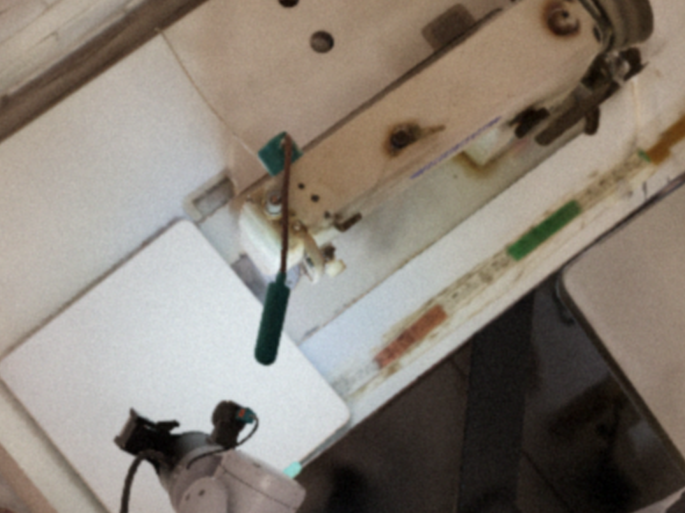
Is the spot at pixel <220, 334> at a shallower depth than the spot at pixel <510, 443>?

Yes.

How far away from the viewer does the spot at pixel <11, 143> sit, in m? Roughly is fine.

1.8 m.

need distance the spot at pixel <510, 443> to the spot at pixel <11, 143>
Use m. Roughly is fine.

1.0 m.

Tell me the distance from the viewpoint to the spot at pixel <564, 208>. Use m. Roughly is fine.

1.9 m.

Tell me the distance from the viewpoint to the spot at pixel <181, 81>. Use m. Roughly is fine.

1.8 m.

